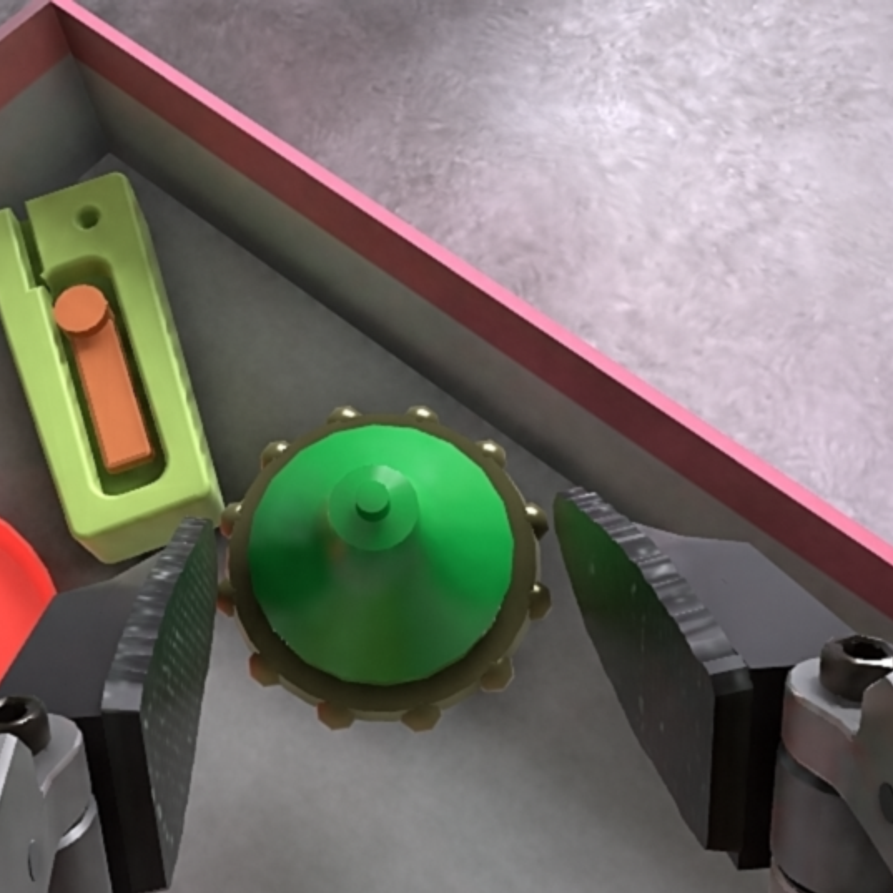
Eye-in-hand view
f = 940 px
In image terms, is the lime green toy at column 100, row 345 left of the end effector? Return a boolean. true
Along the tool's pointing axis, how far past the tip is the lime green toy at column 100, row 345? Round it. about 5 cm
